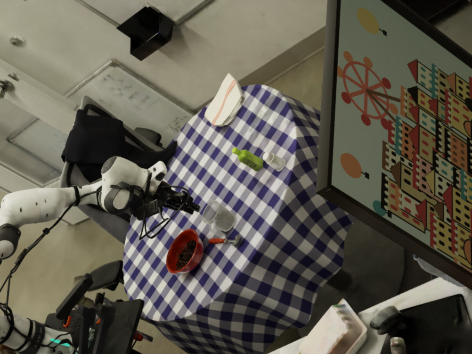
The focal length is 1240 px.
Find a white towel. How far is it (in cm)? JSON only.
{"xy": [225, 110], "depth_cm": 444.8}
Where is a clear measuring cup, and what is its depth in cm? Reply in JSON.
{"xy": [209, 216], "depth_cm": 412.8}
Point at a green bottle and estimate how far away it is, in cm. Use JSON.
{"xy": [246, 156], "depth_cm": 408.4}
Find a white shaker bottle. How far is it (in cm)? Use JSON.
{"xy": [270, 156], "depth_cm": 399.8}
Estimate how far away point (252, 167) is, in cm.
411.9
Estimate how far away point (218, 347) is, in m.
4.24
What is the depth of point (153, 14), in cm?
545.7
